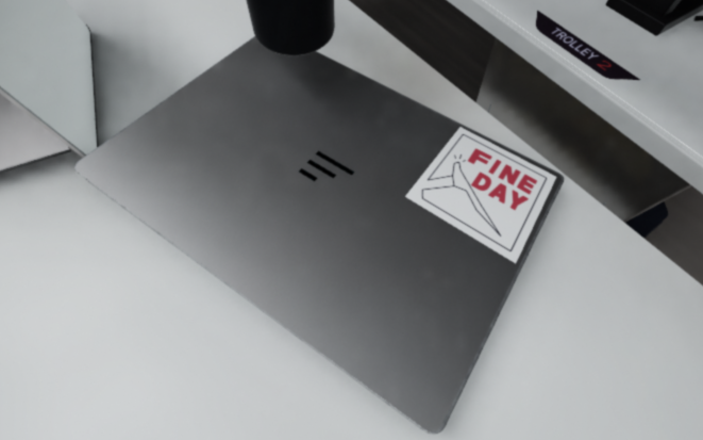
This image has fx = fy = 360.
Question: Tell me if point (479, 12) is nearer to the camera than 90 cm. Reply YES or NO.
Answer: YES

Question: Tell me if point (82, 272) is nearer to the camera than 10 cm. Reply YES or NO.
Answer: NO

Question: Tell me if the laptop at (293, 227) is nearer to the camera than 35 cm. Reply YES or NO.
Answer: YES

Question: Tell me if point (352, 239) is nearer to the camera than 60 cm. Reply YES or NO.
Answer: YES

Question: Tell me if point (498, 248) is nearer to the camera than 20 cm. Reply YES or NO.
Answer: NO

